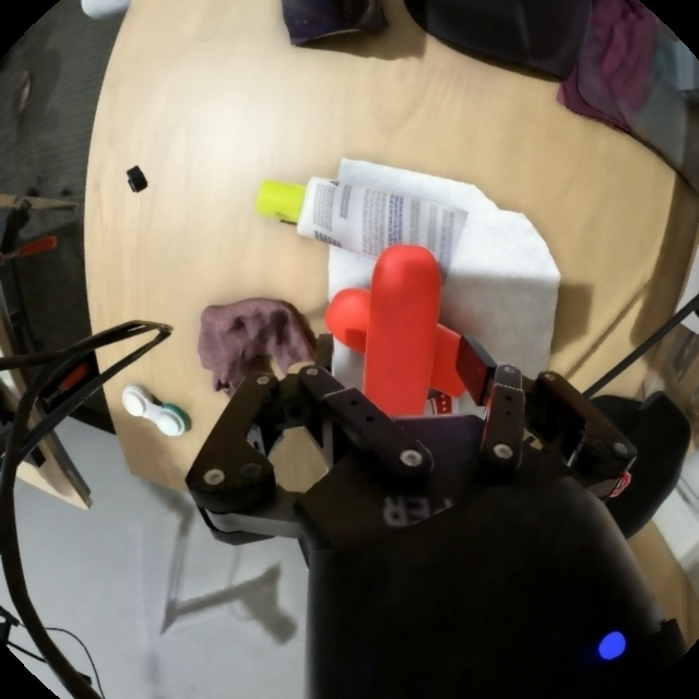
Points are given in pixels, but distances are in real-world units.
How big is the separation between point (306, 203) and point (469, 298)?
124mm

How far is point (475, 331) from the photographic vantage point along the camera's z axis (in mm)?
213

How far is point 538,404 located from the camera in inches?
4.62

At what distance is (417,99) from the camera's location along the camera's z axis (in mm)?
147

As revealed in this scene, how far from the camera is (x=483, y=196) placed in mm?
169

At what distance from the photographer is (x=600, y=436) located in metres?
0.079

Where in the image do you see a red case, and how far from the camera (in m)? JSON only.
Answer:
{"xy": [414, 322], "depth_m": 0.167}

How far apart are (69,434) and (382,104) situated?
1.745 m

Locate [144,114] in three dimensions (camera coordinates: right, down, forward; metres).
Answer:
(-0.144, -0.166, 0.142)

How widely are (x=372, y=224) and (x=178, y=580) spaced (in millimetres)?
1139

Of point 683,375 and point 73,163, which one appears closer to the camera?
point 683,375

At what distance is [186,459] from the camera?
0.277m

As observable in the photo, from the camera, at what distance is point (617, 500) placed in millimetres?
227

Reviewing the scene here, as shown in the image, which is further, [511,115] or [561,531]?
[511,115]

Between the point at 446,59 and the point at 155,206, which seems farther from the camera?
the point at 155,206

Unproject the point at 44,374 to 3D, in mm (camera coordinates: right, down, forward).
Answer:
(-94, 8, 63)

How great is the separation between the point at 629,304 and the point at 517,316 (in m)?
0.131

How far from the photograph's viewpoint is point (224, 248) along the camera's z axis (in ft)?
0.621

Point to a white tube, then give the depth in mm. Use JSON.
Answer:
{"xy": [324, 213], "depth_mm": 151}
